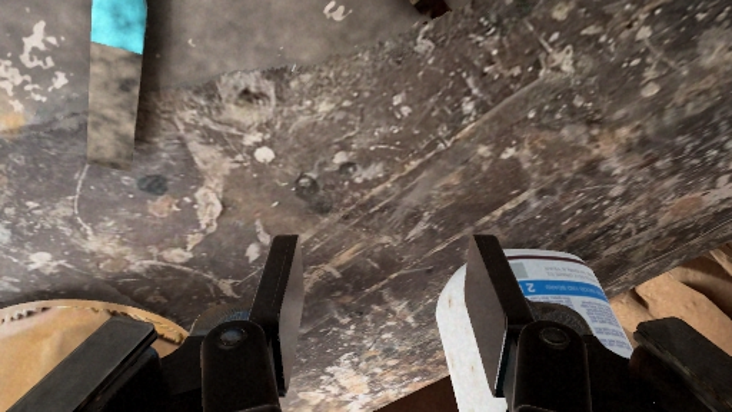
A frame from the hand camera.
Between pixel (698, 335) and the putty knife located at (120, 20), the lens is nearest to pixel (698, 335).
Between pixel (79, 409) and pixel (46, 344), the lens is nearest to pixel (79, 409).
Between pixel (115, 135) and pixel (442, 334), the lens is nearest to pixel (115, 135).
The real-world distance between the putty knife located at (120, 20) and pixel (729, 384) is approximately twenty-three centimetres.
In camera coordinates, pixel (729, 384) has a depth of eight centimetres.
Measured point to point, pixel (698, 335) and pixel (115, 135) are twenty-five centimetres apart.
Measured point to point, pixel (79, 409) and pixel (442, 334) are thirty-five centimetres apart.
